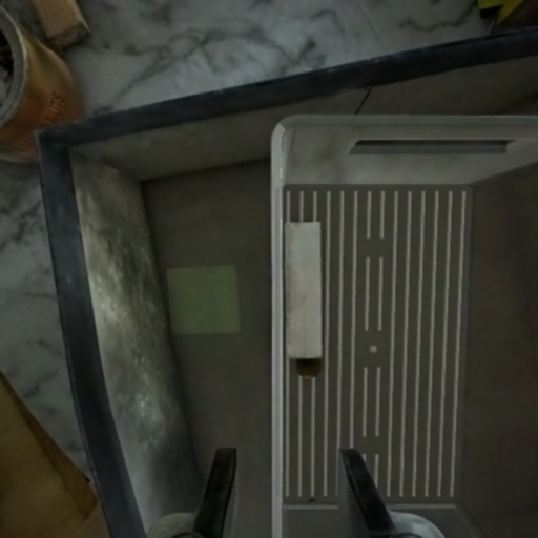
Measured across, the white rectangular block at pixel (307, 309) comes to 1 in.
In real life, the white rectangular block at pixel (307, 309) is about 4 in long.
